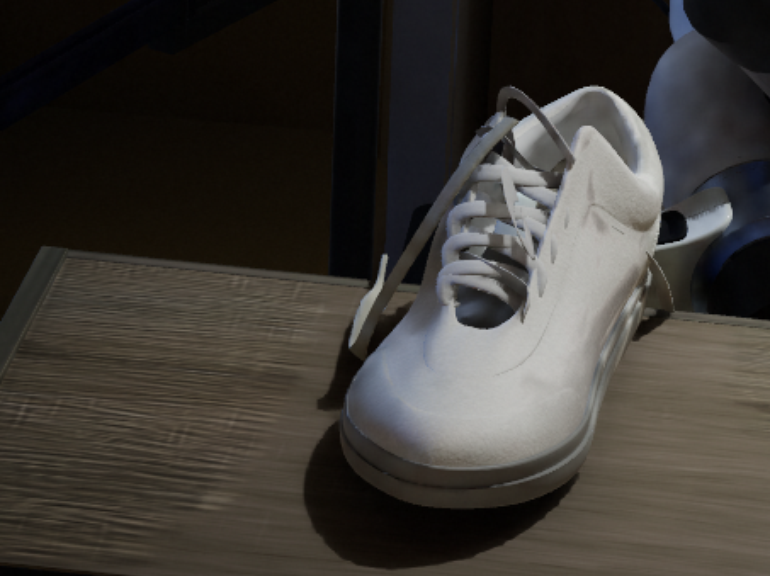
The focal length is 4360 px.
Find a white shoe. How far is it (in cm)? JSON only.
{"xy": [492, 420], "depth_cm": 185.0}
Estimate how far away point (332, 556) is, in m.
1.84
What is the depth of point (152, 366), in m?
1.99
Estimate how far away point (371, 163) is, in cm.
309.4
